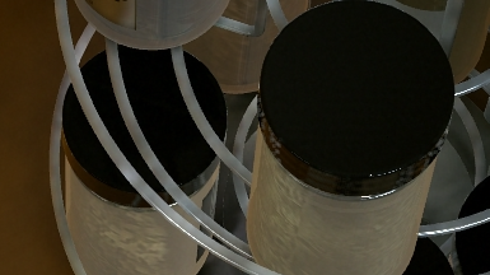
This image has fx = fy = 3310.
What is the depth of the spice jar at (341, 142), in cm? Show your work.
Physical span ≈ 4.2 cm
Edges: (258, 121), (435, 166)
Span in the image = √((435 - 258)² + (166 - 121)²) = 183 px
Distance = focal length · physical span / span in the image = 3310 · 4.2 / 183 = 76.0 cm
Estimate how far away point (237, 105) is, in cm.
100.5
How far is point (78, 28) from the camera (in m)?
1.021
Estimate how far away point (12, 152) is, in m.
1.006
